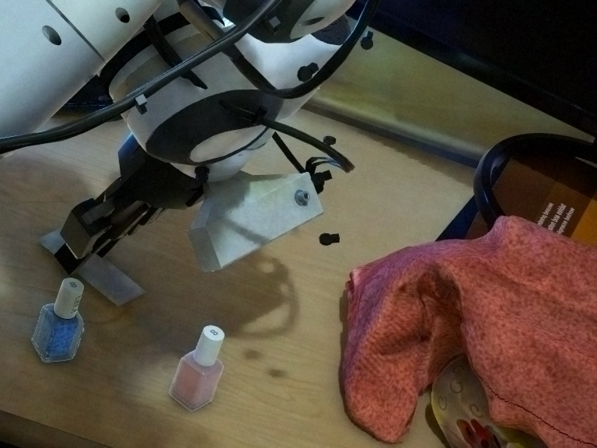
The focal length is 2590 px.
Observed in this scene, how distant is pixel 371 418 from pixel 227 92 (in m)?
0.352

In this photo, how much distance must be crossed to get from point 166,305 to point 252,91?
320 millimetres

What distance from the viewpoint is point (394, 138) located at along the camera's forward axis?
2405mm

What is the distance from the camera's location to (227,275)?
2.165m

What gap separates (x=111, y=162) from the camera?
224.3 cm

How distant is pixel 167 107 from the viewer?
71.54 inches

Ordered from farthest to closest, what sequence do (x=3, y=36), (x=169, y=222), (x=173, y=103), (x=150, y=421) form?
(x=169, y=222)
(x=150, y=421)
(x=173, y=103)
(x=3, y=36)

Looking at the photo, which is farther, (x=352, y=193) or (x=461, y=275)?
(x=352, y=193)

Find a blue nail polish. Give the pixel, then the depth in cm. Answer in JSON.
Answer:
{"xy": [51, 335], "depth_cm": 199.0}

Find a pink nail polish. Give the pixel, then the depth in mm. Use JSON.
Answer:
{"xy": [188, 379], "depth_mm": 2001}

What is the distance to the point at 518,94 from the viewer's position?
221.2 cm

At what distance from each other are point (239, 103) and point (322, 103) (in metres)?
0.575

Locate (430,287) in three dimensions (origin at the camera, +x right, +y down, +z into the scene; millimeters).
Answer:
(103, 50, 2024)

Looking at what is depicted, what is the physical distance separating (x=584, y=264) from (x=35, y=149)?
511 mm

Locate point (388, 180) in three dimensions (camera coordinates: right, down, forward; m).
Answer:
(0.082, -0.039, 2.350)

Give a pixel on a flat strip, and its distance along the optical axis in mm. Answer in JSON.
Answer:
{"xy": [110, 288], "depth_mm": 2092}

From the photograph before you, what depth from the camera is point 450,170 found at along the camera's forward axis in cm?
239.5

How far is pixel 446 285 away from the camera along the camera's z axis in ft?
6.640

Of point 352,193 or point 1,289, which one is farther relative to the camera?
point 352,193

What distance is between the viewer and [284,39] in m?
1.468
